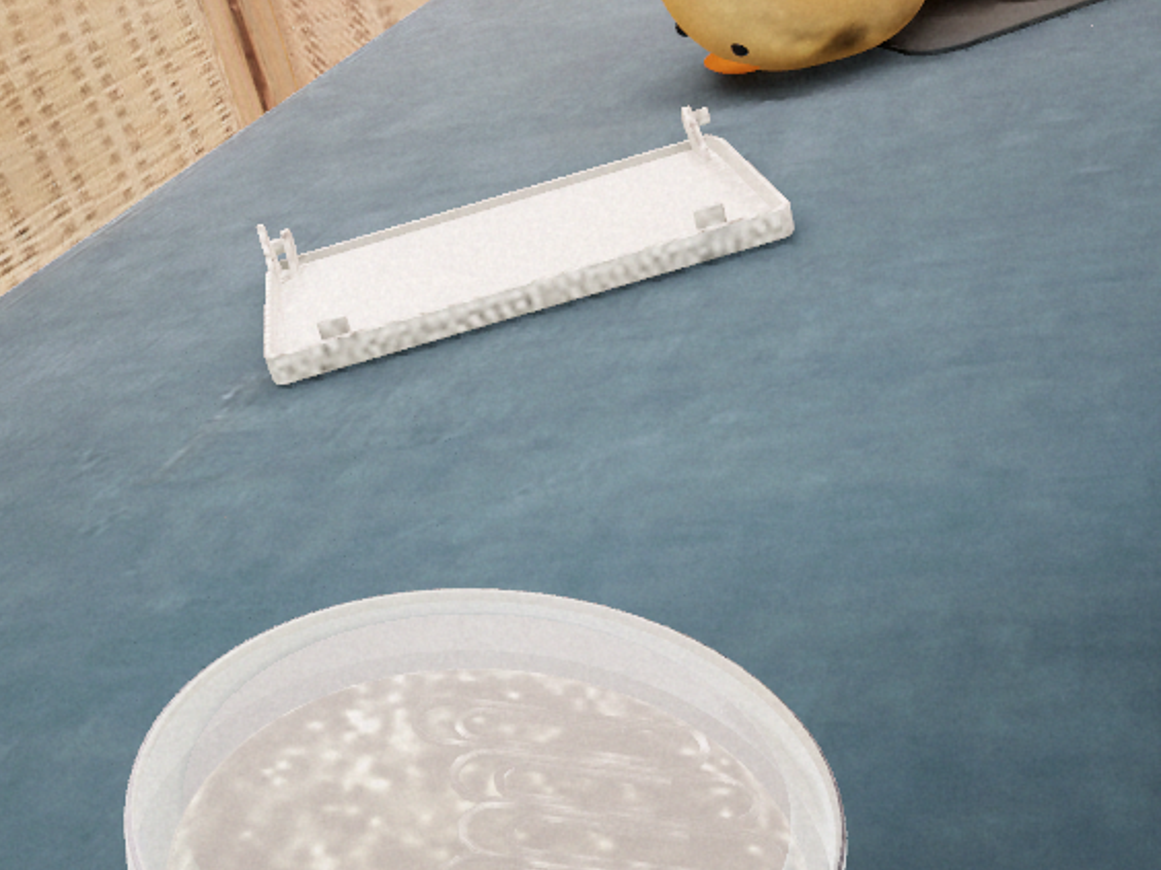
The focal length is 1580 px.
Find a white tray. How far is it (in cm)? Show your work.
Location: (318, 295)
Edge pixels: (265, 306), (753, 167)
Span in the image = sqrt((753 - 265)**2 + (306 - 167)**2) = 507 px
Real span ~ 14.7 cm
Depth = focal length * real span / span in the image = 1580 * 14.7 / 507 = 45.8 cm
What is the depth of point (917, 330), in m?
0.342
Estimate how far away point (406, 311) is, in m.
0.427
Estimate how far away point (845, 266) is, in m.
0.383
